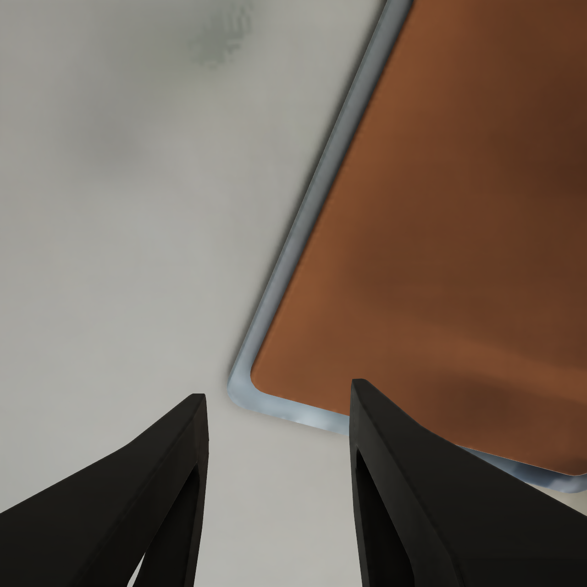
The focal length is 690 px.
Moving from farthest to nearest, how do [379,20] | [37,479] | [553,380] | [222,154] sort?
[37,479] → [553,380] → [222,154] → [379,20]

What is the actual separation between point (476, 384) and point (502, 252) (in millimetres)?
54

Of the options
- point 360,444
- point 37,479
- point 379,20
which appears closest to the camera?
point 360,444

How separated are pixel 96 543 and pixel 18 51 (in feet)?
0.504

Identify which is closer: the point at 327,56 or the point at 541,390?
the point at 327,56

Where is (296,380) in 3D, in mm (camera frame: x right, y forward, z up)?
(1, 240, -30)

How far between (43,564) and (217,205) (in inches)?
6.01

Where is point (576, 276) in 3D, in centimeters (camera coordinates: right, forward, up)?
(8.8, 21.5, 0.5)

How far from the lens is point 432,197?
199mm

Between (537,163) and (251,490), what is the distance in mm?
174

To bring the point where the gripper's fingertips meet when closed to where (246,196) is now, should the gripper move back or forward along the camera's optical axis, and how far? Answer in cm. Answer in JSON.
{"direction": "forward", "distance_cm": 6.9}

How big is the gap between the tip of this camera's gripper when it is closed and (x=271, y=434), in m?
0.132

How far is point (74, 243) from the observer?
0.718 feet

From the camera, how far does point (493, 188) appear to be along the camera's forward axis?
0.647ft

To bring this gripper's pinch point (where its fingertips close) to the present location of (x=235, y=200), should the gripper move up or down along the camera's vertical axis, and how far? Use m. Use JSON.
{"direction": "up", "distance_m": 0.053}

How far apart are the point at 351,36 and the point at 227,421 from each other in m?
0.148

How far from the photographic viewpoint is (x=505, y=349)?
232mm

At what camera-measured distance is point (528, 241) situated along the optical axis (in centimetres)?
20.7

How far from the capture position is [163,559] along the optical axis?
119mm

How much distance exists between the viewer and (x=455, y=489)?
0.079 m

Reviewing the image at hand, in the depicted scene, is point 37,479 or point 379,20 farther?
point 37,479

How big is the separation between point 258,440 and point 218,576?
9.4 cm

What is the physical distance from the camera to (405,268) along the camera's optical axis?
0.698 feet

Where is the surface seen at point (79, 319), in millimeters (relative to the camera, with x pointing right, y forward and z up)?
(-73, 236, -9)

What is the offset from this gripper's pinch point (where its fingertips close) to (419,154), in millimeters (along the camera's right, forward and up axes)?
(38, 51, 63)

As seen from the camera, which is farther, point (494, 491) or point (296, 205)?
point (296, 205)

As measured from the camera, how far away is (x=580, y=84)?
0.180m
